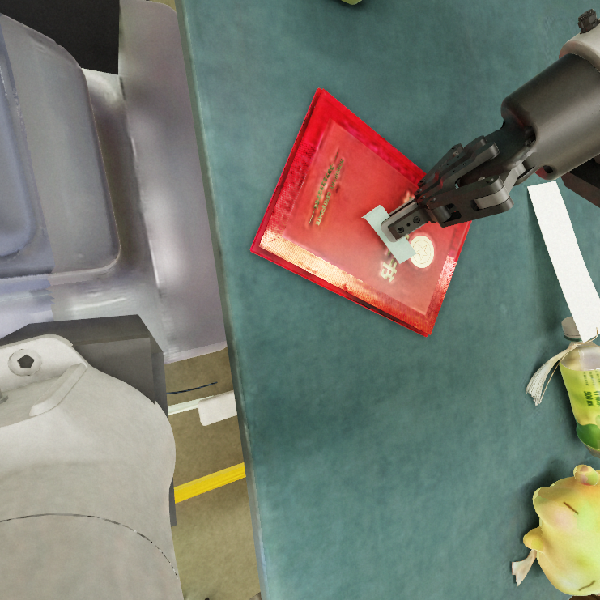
Q: Distance between the surface at 439,481 and the white bookmark at 583,289 please
I need it in cm. Just the number.
A: 31.2
Q: For my depth test, please say which of the pale curved strip at 402,253 and the surface at 461,545 is the farther object.
A: surface at 461,545
Q: Give the depth of the white bookmark at 583,289 relative to the camera. I need it in cm. Just the number.
A: 47.3
Q: Given the surface at 439,481 and the surface at 27,321, return the one closer to the camera.
A: surface at 439,481
Q: For this image, is the camera closer to the surface at 15,272 or not, when compared with the yellow plush toy at 575,532?
A: Yes.
Q: Now find how far the pale curved strip at 402,253 is from the surface at 27,321. I need it in cm. Just the number.
A: 52.9
